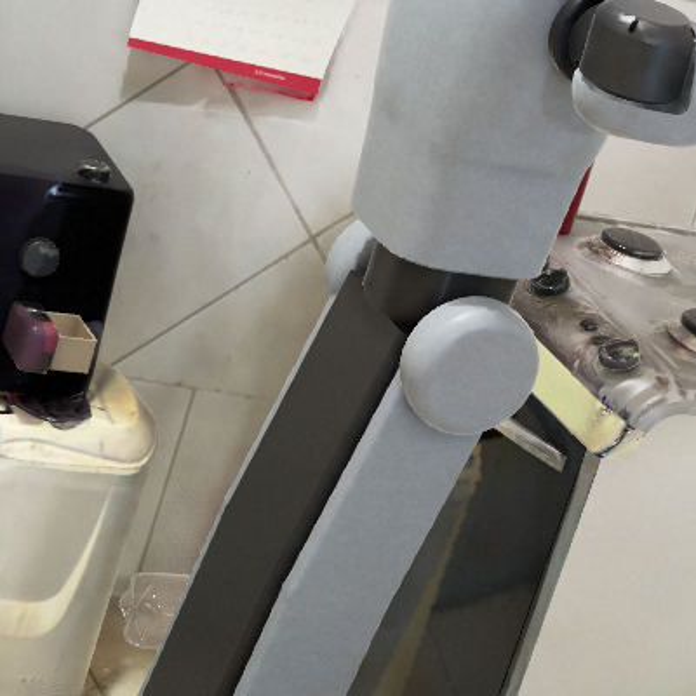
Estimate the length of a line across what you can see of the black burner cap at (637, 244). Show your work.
Physical span ≈ 7.4 cm
Edge pixels: (602, 233), (662, 253)
Apparent span = √((662 − 602)² + (253 − 233)²) = 63 px
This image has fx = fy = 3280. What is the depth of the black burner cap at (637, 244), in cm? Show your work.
Depth = focal length × physical span / apparent span = 3280 × 7.4 / 63 = 385.3 cm
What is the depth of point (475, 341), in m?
3.259
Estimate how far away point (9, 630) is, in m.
4.158
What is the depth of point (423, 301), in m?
3.307
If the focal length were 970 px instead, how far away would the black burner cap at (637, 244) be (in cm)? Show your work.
Depth = focal length × physical span / apparent span = 970 × 7.4 / 63 = 113.9 cm
